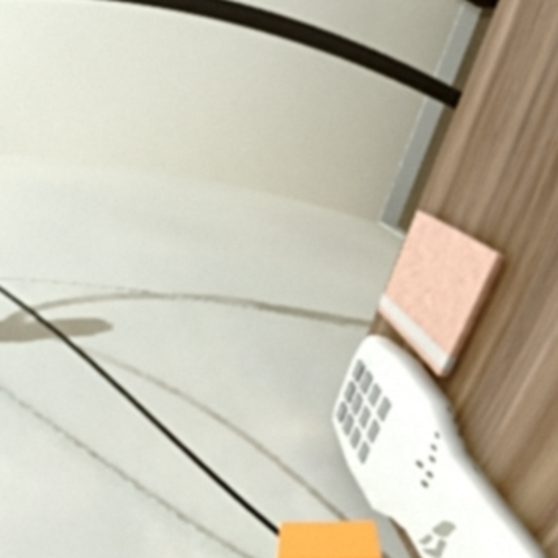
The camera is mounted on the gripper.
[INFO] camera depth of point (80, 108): 132.0 centimetres
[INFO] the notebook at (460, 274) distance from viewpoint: 23.1 centimetres
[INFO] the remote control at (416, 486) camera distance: 20.7 centimetres
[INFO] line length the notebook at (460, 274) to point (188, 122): 136.3 centimetres
